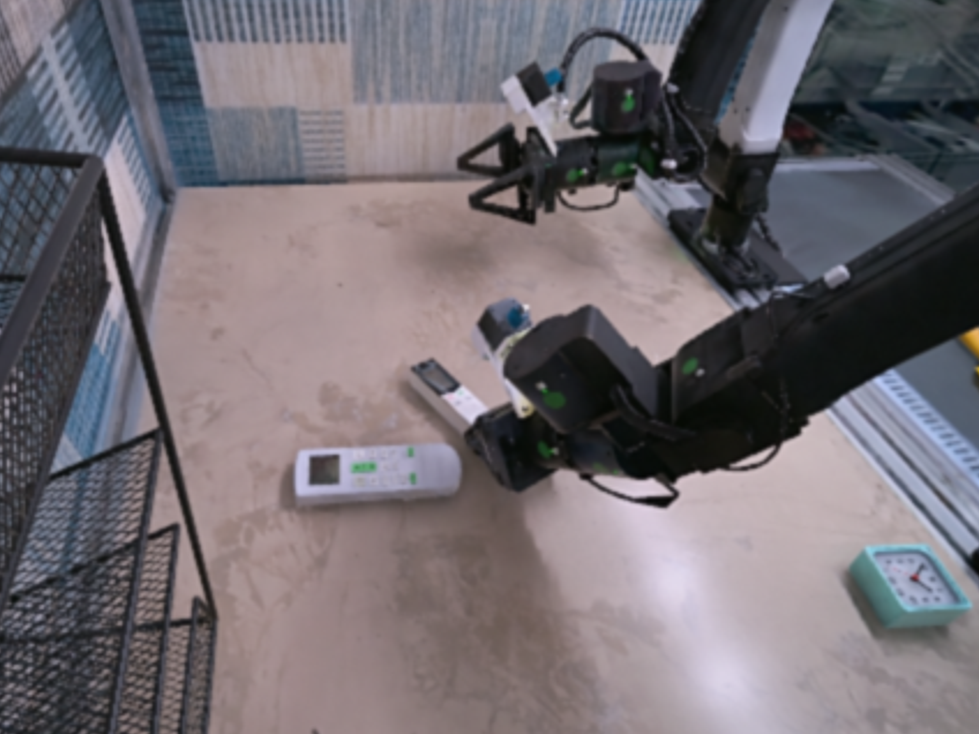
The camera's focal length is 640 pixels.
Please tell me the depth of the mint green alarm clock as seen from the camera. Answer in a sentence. Looking through the camera, the mint green alarm clock is about 513 millimetres away.
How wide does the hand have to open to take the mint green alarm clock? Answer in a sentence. In reality, the mint green alarm clock is 71 millimetres wide.
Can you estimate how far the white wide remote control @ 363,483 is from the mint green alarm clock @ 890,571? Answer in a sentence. Measured point to point, the mint green alarm clock @ 890,571 and the white wide remote control @ 363,483 are 434 millimetres apart.
